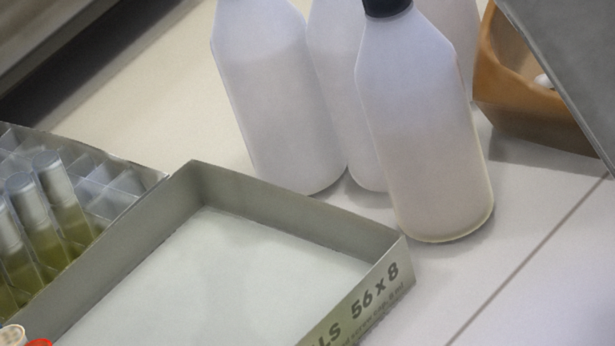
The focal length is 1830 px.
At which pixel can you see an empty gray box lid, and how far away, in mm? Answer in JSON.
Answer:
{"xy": [192, 300], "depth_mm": 941}

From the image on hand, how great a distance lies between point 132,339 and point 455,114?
0.20m

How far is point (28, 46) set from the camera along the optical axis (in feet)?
3.54

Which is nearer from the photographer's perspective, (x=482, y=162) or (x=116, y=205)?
(x=482, y=162)

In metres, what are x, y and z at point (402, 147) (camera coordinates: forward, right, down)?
(0.892, 0.046, -0.012)

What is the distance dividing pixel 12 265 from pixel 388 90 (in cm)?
21.8

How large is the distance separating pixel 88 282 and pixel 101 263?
12 millimetres

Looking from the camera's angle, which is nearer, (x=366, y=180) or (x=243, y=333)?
(x=243, y=333)

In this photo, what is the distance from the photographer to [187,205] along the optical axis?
3.260 feet

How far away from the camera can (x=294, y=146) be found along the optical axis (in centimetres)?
96.5

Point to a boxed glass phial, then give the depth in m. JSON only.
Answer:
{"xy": [68, 210], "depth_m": 0.953}

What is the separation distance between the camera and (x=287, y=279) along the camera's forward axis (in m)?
0.93

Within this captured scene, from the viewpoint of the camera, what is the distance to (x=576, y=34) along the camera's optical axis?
0.50 meters

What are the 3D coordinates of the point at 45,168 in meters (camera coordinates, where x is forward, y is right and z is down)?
(0.935, -0.134, -0.002)

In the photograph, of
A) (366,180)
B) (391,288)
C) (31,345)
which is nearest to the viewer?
(31,345)

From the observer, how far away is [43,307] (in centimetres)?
93.3

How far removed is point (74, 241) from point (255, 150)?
108 mm

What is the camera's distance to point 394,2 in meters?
0.86

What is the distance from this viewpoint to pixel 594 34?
0.50 meters

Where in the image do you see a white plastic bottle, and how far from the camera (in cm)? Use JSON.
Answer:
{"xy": [434, 120], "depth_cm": 88.2}
